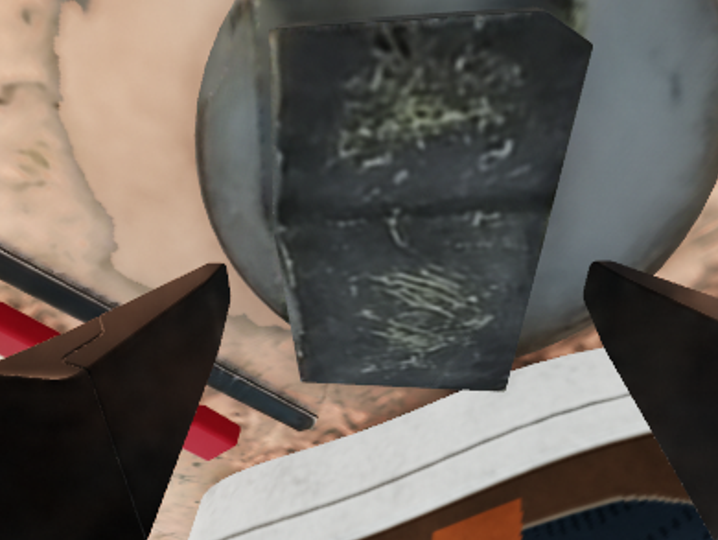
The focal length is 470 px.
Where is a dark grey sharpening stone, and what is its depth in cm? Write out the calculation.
Position in the image: (376, 225)
Opposite edges: (272, 199), (554, 199)
Apparent size = 554 - 272 = 282 px
True size ~ 6.8 cm
Distance from the camera = focal length * true size / apparent size = 470 * 6.8 / 282 = 11.3 cm
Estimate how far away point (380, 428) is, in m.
0.190
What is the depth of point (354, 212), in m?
0.116
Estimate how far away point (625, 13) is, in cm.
9.9
